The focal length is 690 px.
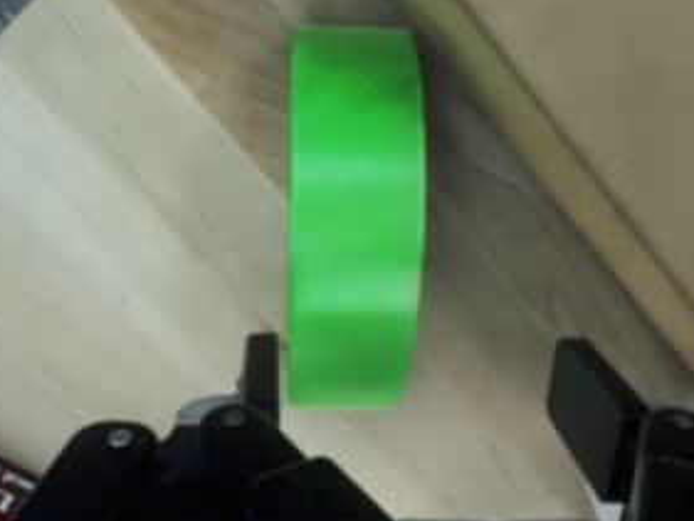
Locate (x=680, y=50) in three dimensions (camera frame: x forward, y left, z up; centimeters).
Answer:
(17.7, -8.3, 5.1)

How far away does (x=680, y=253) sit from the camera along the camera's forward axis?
0.637 ft

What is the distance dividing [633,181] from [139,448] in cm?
14.4

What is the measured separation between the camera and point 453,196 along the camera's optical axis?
0.900ft

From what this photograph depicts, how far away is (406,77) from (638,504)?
156 millimetres

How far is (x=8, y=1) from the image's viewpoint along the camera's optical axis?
1045mm

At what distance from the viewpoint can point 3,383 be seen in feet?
0.943

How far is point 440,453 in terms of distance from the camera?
1.022 feet

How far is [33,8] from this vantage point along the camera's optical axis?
0.245m

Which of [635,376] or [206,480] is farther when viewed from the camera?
[635,376]

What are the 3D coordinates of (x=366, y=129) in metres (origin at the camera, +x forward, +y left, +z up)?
(0.209, -0.006, 0.038)

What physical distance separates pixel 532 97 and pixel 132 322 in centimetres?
18.2

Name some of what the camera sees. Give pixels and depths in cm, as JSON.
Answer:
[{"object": "green arch block", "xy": [354, 206], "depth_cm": 20.4}]

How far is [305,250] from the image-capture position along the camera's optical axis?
0.669ft

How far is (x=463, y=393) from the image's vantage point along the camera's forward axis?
303mm

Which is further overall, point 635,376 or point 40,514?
point 635,376

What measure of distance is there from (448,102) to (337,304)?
0.323 feet
